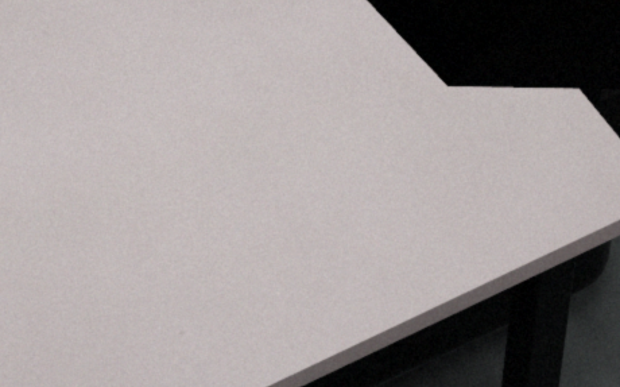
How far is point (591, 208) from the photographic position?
318.0 cm

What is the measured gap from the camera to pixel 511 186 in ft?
10.476

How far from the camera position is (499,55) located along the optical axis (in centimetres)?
203.5

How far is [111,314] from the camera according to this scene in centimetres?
309.9

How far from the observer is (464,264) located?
314.0 centimetres

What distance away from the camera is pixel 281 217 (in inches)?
124.67

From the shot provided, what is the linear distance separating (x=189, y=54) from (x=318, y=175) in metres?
0.178

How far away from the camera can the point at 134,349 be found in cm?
307.8

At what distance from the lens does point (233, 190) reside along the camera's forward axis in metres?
3.184

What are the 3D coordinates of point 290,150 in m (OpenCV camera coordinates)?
(-0.017, -0.038, 3.212)

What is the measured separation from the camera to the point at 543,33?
2024 millimetres

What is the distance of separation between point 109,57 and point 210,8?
4.22 inches

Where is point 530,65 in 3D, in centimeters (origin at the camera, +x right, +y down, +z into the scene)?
(12.3, -7.2, 205.1)

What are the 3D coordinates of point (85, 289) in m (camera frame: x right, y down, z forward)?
(-0.191, 0.082, 3.115)
